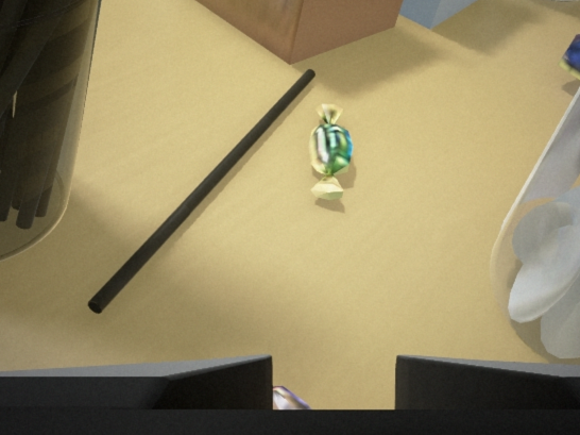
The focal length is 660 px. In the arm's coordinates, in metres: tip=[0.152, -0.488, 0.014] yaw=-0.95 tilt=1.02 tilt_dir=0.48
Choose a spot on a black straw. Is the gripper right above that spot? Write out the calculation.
Black straw: pixel (160, 236)
Spot straight below the gripper: below the picture
Offset right in the picture ≈ -0.046 m
Offset up in the picture ≈ 0.115 m
Picture right, in the arm's axes = (cos(yaw), sin(yaw)) = (cos(-0.95), sin(-0.95)) = (0.582, -0.813)
Picture up, in the arm's axes = (-sin(yaw), cos(yaw)) = (0.813, 0.582)
Move = offset right · picture right + offset up · picture up = -0.046 · (0.582, -0.813) + 0.115 · (0.813, 0.582) = (0.067, 0.104) m
Target = tip + move = (0.152, -0.488) + (0.067, 0.104) = (0.219, -0.384) m
Distance to move = √(0.067² + 0.104²) = 0.124 m
Lined up (within 0.02 m)? 0.124 ≥ 0.02, so no
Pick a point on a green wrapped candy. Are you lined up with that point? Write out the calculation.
Green wrapped candy: pixel (329, 161)
Spot straight below the gripper: below the picture
Offset right in the picture ≈ 0.022 m
Offset up in the picture ≈ 0.175 m
Picture right, in the arm's axes = (cos(yaw), sin(yaw)) = (cos(-0.95), sin(-0.95)) = (0.582, -0.813)
Picture up, in the arm's axes = (-sin(yaw), cos(yaw)) = (0.813, 0.582)
Move = offset right · picture right + offset up · picture up = 0.022 · (0.582, -0.813) + 0.175 · (0.813, 0.582) = (0.155, 0.084) m
Target = tip + move = (0.152, -0.488) + (0.155, 0.084) = (0.307, -0.404) m
Distance to move = √(0.155² + 0.084²) = 0.176 m
Lined up (within 0.02 m)? 0.176 ≥ 0.02, so no
